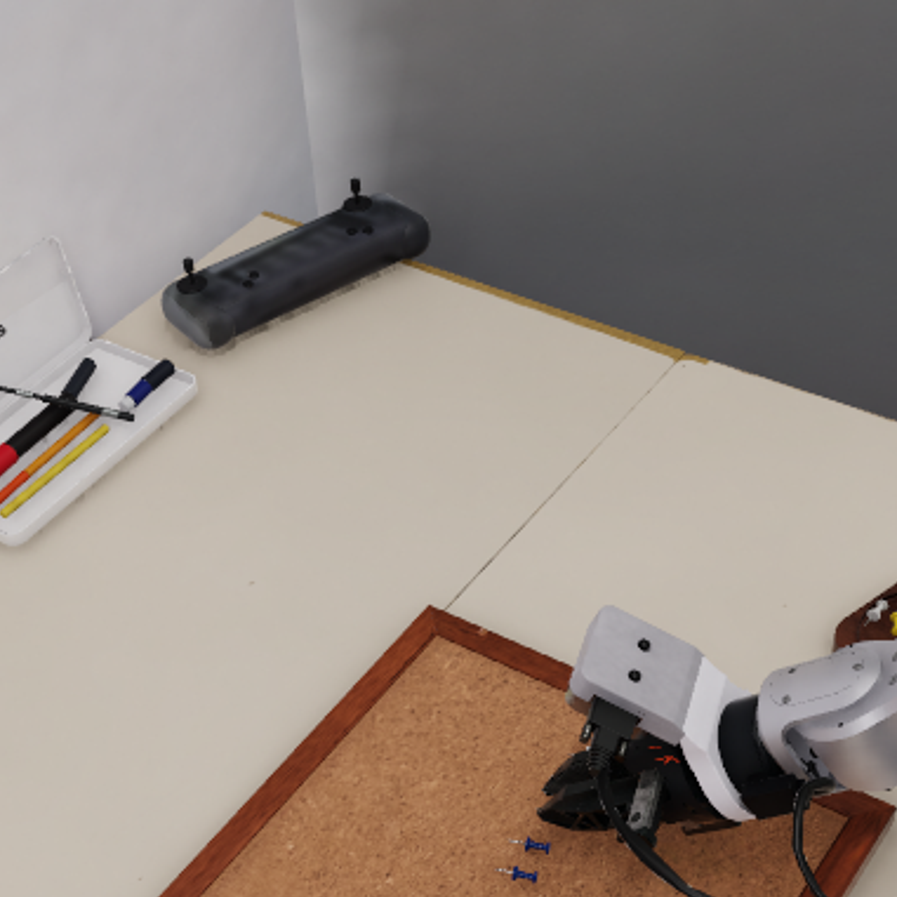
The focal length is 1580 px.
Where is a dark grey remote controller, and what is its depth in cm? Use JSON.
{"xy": [399, 236], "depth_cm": 122.4}
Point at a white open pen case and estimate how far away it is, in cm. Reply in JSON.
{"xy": [34, 337], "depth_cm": 116.7}
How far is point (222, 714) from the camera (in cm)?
94.6
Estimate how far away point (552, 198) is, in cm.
139.9
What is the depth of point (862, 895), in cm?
81.4
